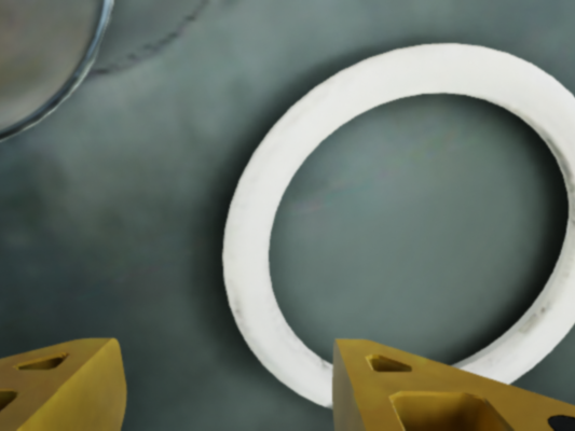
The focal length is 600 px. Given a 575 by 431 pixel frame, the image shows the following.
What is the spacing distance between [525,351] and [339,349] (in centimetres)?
7.9

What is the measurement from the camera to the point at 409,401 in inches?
2.80

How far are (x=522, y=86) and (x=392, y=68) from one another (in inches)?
1.10

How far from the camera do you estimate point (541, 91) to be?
0.399 feet

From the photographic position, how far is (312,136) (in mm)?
118

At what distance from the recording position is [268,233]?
4.93 inches

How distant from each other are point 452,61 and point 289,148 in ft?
0.119

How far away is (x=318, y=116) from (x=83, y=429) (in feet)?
0.227

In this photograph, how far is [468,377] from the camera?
75 millimetres

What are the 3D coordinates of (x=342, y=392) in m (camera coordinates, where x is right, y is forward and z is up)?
(0.008, 0.083, -0.025)

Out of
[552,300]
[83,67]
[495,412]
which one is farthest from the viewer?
[552,300]

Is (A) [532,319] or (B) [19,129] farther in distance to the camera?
(A) [532,319]

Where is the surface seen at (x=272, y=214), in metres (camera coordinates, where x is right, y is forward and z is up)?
(-0.003, 0.124, 0.000)

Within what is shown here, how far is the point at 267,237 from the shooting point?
0.411 feet

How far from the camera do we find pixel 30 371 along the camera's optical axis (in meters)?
0.078

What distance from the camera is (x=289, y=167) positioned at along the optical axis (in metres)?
0.120

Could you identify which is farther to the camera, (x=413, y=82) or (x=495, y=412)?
(x=413, y=82)

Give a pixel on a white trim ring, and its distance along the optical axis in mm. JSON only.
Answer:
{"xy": [410, 65], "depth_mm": 116}
